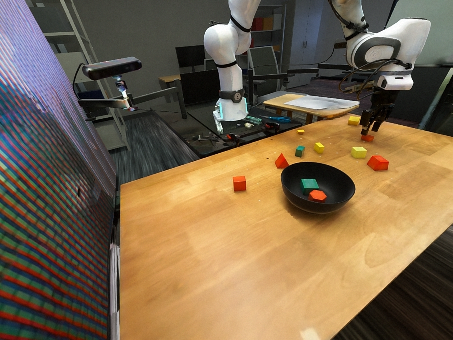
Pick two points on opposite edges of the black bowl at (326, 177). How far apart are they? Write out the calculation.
True size ≈ 16.9 cm
Edge pixels: (282, 188), (355, 188)
Size in pixels = 355 − 282 = 73 px
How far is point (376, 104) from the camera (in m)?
0.624
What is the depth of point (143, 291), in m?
0.327
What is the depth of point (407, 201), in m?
0.446
